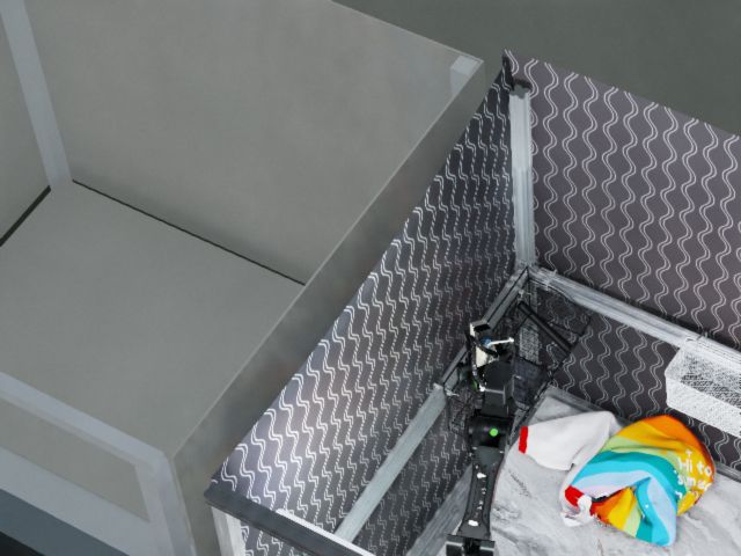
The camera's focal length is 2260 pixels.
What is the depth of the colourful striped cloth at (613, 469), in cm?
478.9
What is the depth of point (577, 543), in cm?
471.5
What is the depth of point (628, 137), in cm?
425.5
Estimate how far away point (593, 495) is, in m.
4.732
